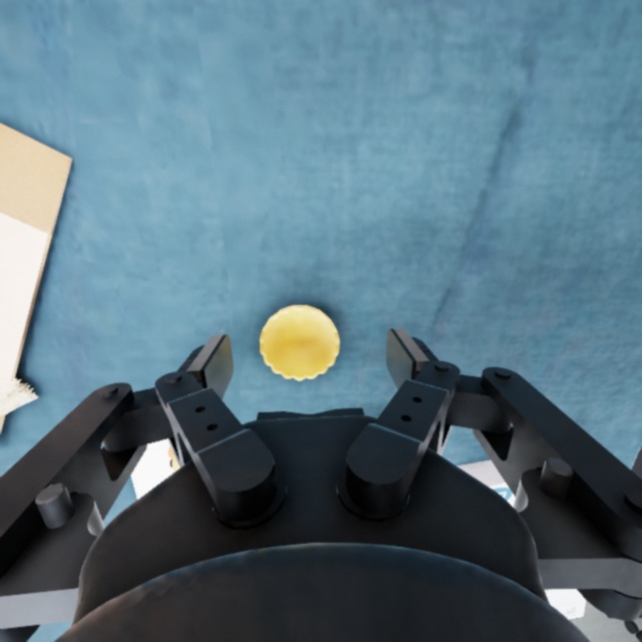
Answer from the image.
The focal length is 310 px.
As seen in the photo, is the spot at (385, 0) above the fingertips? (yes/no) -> yes
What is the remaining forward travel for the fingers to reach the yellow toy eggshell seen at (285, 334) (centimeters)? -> 3.7 cm
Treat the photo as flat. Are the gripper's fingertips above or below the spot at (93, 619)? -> above
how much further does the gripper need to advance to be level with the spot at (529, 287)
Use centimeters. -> 4.0 cm
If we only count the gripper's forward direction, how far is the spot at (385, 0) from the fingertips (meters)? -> 0.041 m
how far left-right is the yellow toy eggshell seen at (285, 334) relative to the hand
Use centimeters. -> left 1.5 cm
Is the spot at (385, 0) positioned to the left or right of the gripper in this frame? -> right
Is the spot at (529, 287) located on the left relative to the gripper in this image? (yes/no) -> no
